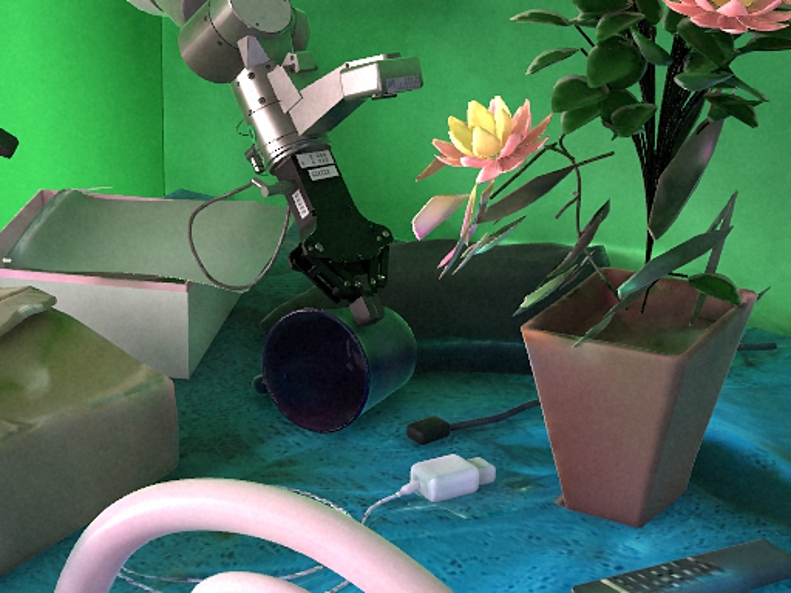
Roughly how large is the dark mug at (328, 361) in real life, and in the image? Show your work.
Actual size ~ 12.3 cm
Opposite edges: (274, 402), (394, 312)
Size in the image = sqrt((394 - 274)**2 + (402 - 312)**2) = 150 px
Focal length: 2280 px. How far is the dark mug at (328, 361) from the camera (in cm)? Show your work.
Distance = focal length * actual size / size in the image = 2280 * 12.3 / 150 = 187.0 cm
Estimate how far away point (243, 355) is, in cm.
192.1
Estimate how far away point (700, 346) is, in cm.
157.0
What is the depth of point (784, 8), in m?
1.514
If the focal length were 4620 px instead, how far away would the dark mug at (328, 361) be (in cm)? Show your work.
Distance = focal length * actual size / size in the image = 4620 * 12.3 / 150 = 378.8 cm
